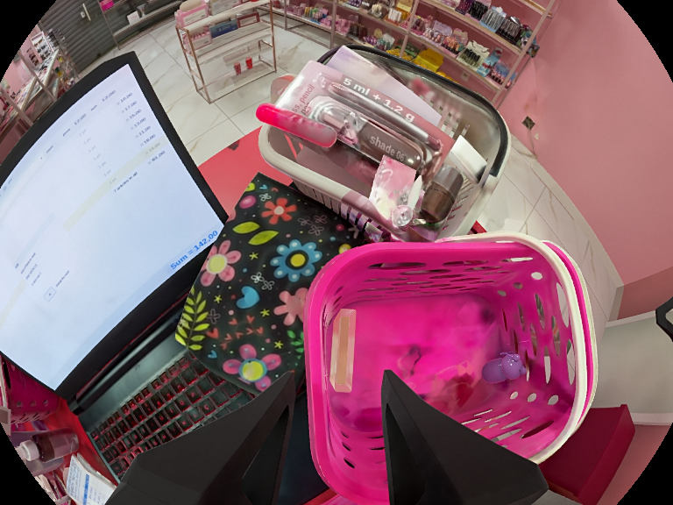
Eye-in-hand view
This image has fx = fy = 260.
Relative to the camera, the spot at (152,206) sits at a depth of 191 mm.
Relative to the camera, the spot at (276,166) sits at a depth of 195 mm.
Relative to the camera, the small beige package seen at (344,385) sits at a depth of 167 mm.
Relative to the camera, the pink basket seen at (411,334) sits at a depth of 256 mm.
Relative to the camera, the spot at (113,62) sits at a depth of 112 mm.
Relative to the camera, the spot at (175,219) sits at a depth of 211 mm.
